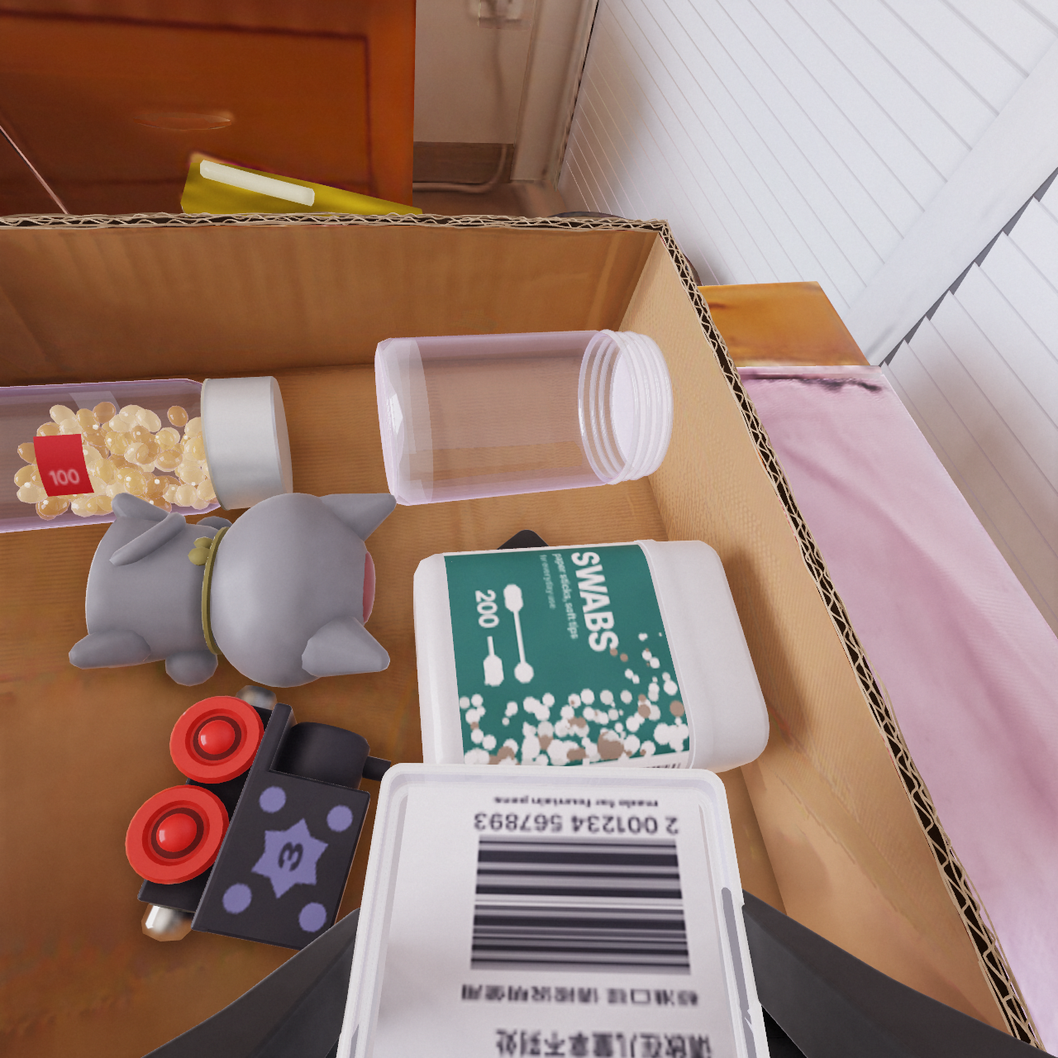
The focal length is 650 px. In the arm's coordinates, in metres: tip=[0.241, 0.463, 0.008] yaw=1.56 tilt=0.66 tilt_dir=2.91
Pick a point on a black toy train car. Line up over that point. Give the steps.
Black toy train car: pixel (283, 859)
Spot straight below the gripper: (484, 919)
Error right in the picture ~ -0.049 m
Error up in the picture ~ 0.012 m
Picture right, in the arm's axes = (cos(yaw), sin(yaw)) = (cos(1.56), sin(1.56)) = (0.011, 1.000)
Picture up, in the arm's axes = (-sin(yaw), cos(yaw)) = (-1.000, 0.011)
Move = error right * picture right + error up * picture up = -0.049 * (0.011, 1.000) + 0.012 * (-1.000, 0.011) = (-0.013, -0.049) m
New position = tip + move = (0.241, 0.463) + (-0.013, -0.049) = (0.228, 0.414) m
Distance to move = sqrt((-0.013)**2 + (-0.049)**2) = 0.051 m
Lined up before moving (within 0.02 m)? 0.051 >= 0.02, so no
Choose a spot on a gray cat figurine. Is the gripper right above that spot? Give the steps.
Gray cat figurine: pixel (200, 582)
Spot straight below the gripper: (484, 919)
Error right in the picture ~ -0.080 m
Error up in the picture ~ 0.075 m
Picture right, in the arm's axes = (cos(yaw), sin(yaw)) = (cos(1.56), sin(1.56)) = (0.011, 1.000)
Picture up, in the arm's axes = (-sin(yaw), cos(yaw)) = (-1.000, 0.011)
Move = error right * picture right + error up * picture up = -0.080 * (0.011, 1.000) + 0.075 * (-1.000, 0.011) = (-0.076, -0.079) m
New position = tip + move = (0.241, 0.463) + (-0.076, -0.079) = (0.165, 0.384) m
Distance to move = sqrt((-0.076)**2 + (-0.079)**2) = 0.110 m
Lined up (within 0.02 m)? 0.110 >= 0.02, so no
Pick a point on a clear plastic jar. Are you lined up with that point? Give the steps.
Clear plastic jar: pixel (526, 408)
Spot straight below the gripper: (484, 919)
Error right in the picture ~ 0.003 m
Error up in the picture ~ 0.132 m
Picture right, in the arm's axes = (cos(yaw), sin(yaw)) = (cos(1.56), sin(1.56)) = (0.011, 1.000)
Picture up, in the arm's axes = (-sin(yaw), cos(yaw)) = (-1.000, 0.011)
Move = error right * picture right + error up * picture up = 0.003 * (0.011, 1.000) + 0.132 * (-1.000, 0.011) = (-0.132, 0.004) m
New position = tip + move = (0.241, 0.463) + (-0.132, 0.004) = (0.109, 0.467) m
Distance to move = sqrt((-0.132)**2 + 0.004**2) = 0.132 m
Lined up (within 0.02 m)? 0.132 >= 0.02, so no
